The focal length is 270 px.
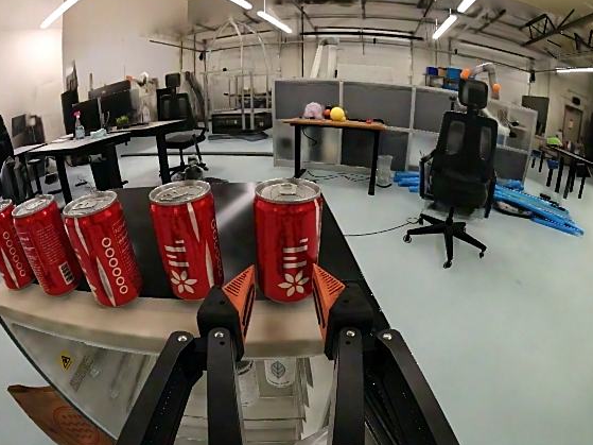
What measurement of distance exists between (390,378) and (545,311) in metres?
1.88

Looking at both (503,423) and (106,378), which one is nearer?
(106,378)

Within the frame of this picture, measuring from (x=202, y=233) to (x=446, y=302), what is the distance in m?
1.51

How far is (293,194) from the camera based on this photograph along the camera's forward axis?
21.1 centimetres

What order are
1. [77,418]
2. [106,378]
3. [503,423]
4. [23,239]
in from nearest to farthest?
[23,239]
[106,378]
[77,418]
[503,423]

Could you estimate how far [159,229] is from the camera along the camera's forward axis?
19.7 cm

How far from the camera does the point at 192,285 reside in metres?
0.22

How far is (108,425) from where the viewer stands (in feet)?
1.10

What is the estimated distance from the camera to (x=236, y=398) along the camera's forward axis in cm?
8.7

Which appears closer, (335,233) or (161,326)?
(161,326)

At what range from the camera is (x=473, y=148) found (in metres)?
1.42

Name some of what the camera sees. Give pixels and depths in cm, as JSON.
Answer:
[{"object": "red soda can", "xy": [59, 255], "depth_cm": 19.8}]

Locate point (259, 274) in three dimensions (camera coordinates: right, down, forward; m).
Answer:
(-0.033, 0.046, 0.236)

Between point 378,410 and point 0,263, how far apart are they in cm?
40.1

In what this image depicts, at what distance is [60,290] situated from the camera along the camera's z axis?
7.98 inches

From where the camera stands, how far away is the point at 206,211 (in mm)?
205

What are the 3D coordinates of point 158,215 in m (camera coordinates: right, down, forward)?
(-0.106, -0.005, 0.190)

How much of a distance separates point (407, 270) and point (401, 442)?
5.454 ft
